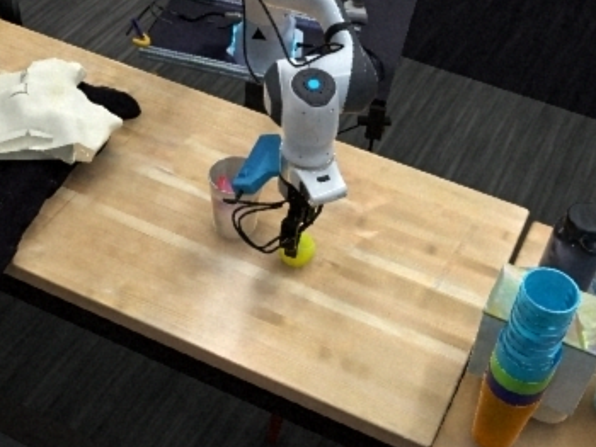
- Distance from camera: which is greater, the white cloth seen at (x=22, y=119) or the tall orange cup seen at (x=501, y=430)?
= white cloth
- the camera and the point at (x=159, y=243) more than 1 metre apart?
= yes
- Say the depth of the point at (x=84, y=264). Give it in metres. Digits only.
= 1.60
- I want to know how far the point at (x=68, y=89) is from the camera. Give it in metres. Digits only.
= 1.80
- How far does the camera sit from the point at (x=196, y=26) (metres)? Digits only.
= 2.31
- How far is the point at (x=283, y=80) to the tall orange cup seen at (x=501, y=430) (metres)? Digits only.
= 0.62
- Can you tell me which is farther away, the point at (x=114, y=68) or the point at (x=283, y=80)?
= point at (x=114, y=68)
- How far off is the white cloth seen at (x=22, y=119) from the point at (x=196, y=26) (metres)? Digits only.
= 0.75
